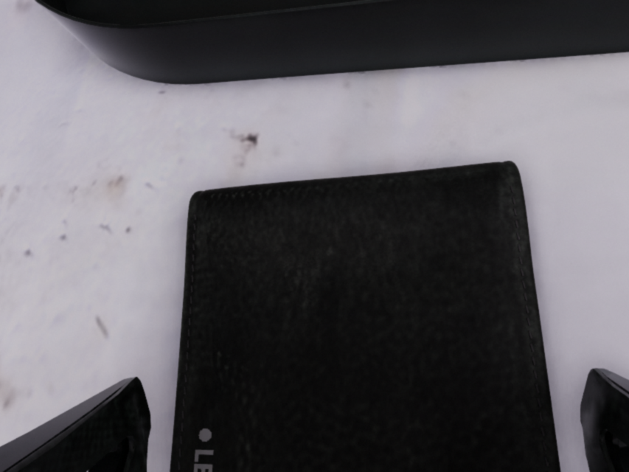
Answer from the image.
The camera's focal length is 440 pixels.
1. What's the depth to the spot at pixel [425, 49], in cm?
It's roughly 13.7 cm from the lens.
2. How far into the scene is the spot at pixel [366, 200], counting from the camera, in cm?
I'd estimate 11.9 cm.
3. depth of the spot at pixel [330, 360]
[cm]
The camera is 11.2 cm from the spot at pixel [330, 360].
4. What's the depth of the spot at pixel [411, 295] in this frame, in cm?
11.1 cm or so.
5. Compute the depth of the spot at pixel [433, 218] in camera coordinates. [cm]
Looks like 11.3 cm.
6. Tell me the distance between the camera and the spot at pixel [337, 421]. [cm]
10.7 cm or so.
